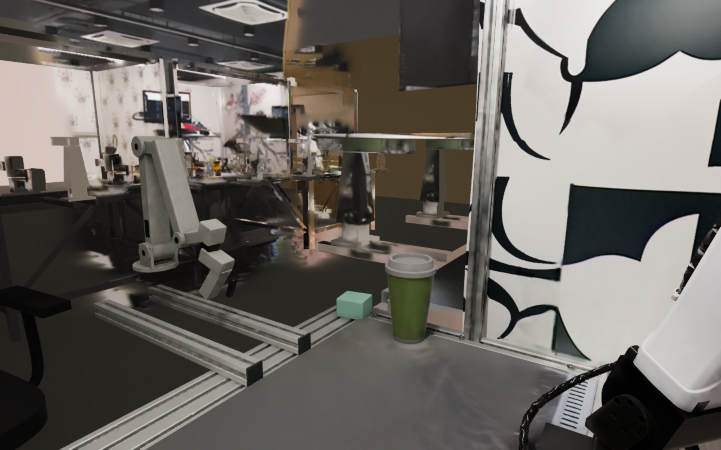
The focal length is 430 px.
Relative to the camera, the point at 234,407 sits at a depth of 57 cm.
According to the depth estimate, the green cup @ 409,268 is 71 cm from the camera.
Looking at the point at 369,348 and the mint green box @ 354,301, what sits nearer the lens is the point at 369,348.
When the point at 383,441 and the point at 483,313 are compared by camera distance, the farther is the point at 483,313.
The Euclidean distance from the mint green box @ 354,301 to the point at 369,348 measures 14 cm.
